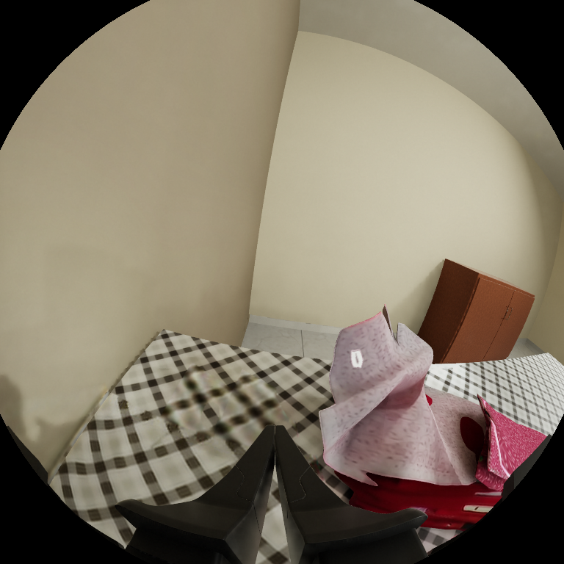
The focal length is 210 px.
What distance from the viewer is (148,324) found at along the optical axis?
262 millimetres

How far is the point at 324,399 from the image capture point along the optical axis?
0.219m

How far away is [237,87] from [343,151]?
121.3 cm

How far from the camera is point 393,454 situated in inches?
4.08

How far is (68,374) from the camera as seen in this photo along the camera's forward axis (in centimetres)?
10.9

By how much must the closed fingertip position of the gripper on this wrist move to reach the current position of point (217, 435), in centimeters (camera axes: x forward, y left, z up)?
(6.6, 5.5, -6.5)

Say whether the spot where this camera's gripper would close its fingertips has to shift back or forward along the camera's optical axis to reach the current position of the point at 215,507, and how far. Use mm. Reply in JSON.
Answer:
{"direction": "back", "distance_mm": 57}

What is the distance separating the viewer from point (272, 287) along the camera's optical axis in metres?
1.687

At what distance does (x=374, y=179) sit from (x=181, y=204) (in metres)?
1.529

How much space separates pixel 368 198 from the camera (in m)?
1.440

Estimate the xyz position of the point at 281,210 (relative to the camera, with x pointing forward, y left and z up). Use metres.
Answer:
(1.490, 0.003, 0.517)

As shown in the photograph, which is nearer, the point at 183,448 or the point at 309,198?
the point at 183,448

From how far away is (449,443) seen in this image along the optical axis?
0.109 m

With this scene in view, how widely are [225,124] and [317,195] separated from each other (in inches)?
45.69

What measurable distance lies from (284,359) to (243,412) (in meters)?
0.106

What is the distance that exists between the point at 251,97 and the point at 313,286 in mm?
1374

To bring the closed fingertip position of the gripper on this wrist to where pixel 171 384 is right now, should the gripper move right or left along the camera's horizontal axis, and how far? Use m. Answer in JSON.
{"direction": "left", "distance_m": 0.119}

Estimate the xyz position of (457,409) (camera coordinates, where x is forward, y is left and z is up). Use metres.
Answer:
(0.146, -0.188, -0.136)

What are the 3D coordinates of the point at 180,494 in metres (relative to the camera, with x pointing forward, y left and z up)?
(0.091, 0.077, -0.160)

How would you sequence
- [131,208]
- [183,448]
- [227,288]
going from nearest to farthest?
1. [183,448]
2. [131,208]
3. [227,288]

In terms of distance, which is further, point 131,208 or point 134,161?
point 131,208

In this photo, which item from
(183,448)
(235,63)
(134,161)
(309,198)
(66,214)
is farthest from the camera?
(309,198)

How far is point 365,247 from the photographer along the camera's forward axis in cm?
156.6

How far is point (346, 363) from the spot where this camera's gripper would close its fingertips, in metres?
0.077

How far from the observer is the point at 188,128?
24.7 cm

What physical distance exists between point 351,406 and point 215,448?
12.3cm

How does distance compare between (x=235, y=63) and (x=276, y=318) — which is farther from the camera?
(x=276, y=318)
